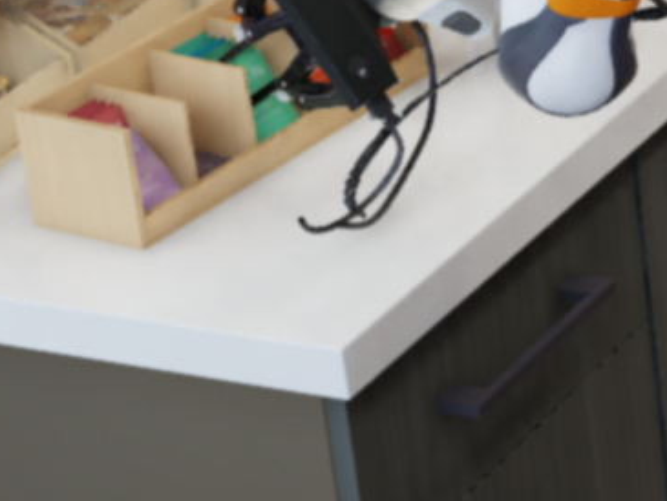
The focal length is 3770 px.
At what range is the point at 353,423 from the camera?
2656 mm

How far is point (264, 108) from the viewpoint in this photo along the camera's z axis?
290.1cm

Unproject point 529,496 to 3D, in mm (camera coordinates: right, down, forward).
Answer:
(150, 188, 2890)

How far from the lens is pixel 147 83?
290.9 centimetres

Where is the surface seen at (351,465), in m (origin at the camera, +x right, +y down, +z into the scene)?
(0.013, 0.152, 2.666)

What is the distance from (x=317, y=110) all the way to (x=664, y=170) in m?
0.297

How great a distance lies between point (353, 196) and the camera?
271.9 cm

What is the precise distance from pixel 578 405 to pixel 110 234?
0.406 metres

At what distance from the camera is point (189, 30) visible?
2936 millimetres

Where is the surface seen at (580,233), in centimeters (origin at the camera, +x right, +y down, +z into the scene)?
(19.1, -1.3, 291.0)

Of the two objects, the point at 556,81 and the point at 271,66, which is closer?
the point at 556,81

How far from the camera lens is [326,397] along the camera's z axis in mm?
2651

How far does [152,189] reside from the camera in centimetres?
281.8

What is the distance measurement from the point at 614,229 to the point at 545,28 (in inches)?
13.75

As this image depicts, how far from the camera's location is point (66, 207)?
9.240 feet

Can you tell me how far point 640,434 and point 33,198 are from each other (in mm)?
547

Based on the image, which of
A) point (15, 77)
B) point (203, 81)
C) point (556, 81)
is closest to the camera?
point (556, 81)

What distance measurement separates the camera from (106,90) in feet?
9.333

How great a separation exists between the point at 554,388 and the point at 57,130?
0.438 metres

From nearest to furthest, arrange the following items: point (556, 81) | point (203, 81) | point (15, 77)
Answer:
point (556, 81), point (203, 81), point (15, 77)

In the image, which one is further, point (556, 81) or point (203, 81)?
point (203, 81)

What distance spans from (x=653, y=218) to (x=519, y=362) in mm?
277
